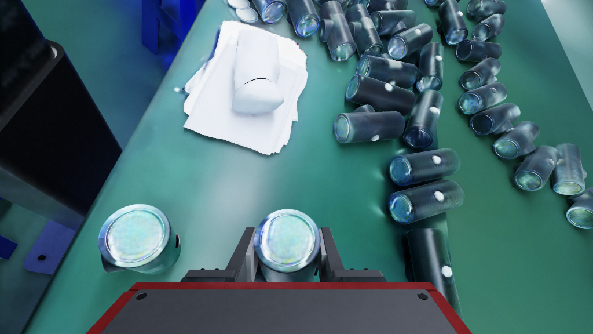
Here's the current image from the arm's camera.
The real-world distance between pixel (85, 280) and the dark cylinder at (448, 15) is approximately 0.86 m.
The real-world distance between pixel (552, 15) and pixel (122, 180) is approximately 1.52 m.
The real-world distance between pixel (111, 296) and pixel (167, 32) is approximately 1.48 m.
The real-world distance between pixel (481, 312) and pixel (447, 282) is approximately 0.13 m.
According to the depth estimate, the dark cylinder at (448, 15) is 0.65 m from the camera.
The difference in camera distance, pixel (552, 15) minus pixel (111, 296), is 0.75 m.
